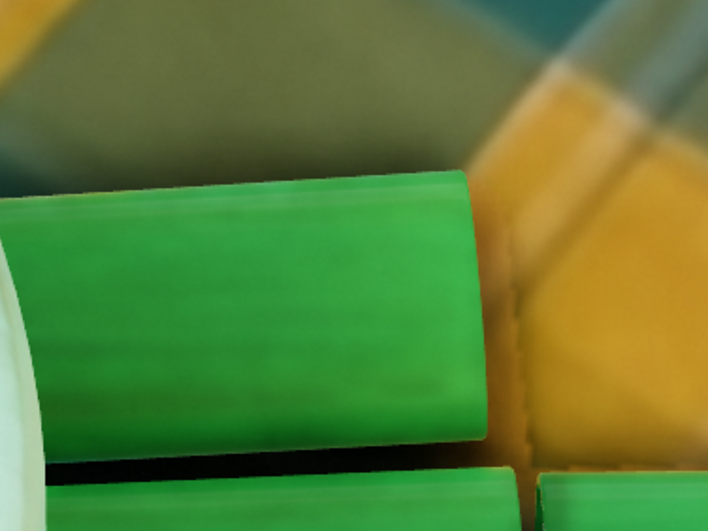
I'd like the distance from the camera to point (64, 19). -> 52.8 cm or so.
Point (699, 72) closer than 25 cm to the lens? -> no
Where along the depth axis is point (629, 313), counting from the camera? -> About 51.3 cm from the camera.
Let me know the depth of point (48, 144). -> That's 52.1 cm.
